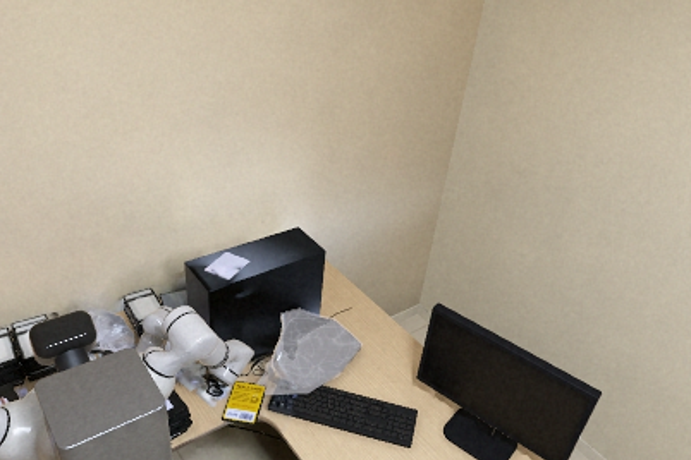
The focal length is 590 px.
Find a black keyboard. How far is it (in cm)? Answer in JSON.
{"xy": [356, 414], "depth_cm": 175.2}
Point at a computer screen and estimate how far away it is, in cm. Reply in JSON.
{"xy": [533, 402], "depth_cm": 154.5}
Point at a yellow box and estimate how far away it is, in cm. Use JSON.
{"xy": [244, 402], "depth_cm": 177.2}
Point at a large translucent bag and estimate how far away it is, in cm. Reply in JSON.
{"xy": [317, 349], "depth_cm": 185.2}
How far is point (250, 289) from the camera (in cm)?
174.0
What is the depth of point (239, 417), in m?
1.72
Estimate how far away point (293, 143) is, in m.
2.18
